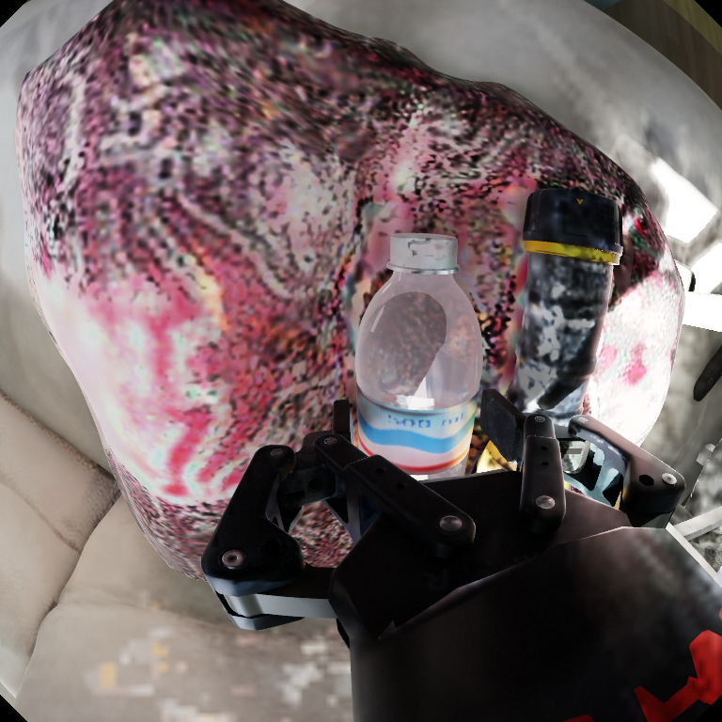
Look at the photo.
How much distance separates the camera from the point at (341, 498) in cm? about 11.7 centimetres
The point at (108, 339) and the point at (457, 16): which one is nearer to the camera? the point at (108, 339)
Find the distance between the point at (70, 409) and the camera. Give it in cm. about 28.1 centimetres
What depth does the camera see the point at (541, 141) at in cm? about 13.2 centimetres
